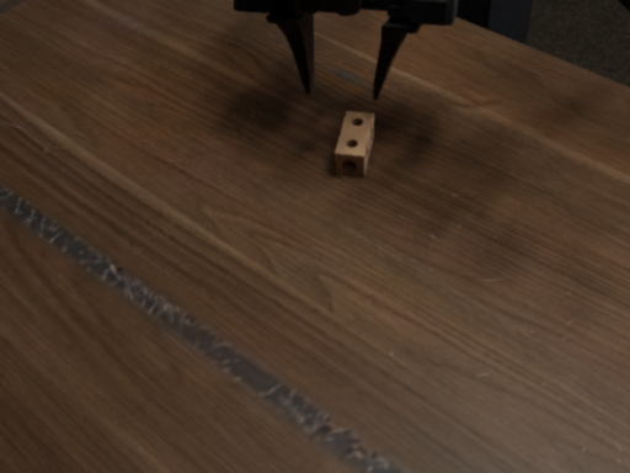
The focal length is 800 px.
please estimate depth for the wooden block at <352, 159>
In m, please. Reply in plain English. Maybe 0.697 m.
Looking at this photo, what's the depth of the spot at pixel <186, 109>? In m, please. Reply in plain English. The spot at pixel <186, 109> sits about 0.791 m away.
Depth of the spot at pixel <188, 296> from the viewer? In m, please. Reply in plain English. Its depth is about 0.631 m.
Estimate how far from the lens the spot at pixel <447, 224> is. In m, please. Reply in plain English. 0.668 m or so.
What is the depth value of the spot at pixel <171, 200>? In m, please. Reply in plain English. I'd say 0.705 m.
